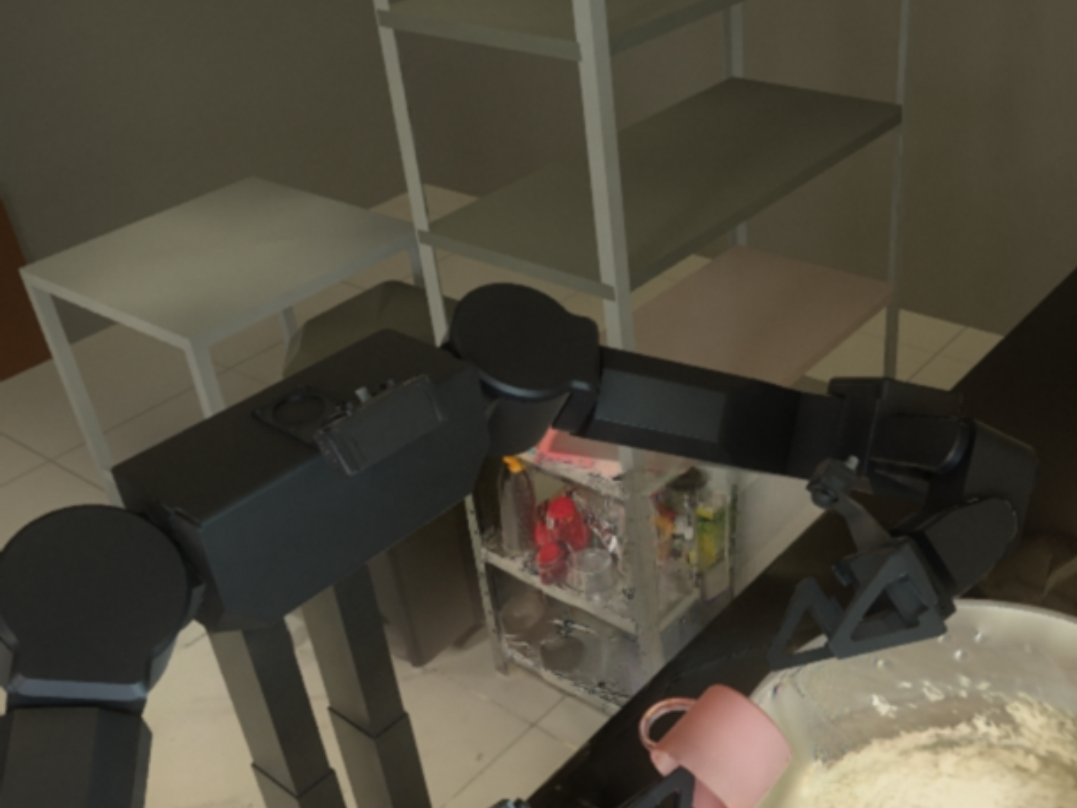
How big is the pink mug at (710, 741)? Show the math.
Actual span ≈ 10.0 cm
Endpoints: (667, 698), (765, 796)
Span in pixels = sqrt((765 - 667)^2 + (796 - 698)^2) = 139 px
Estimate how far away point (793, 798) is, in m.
1.126
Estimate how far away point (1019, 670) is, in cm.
111.9
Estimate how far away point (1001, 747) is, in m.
1.172
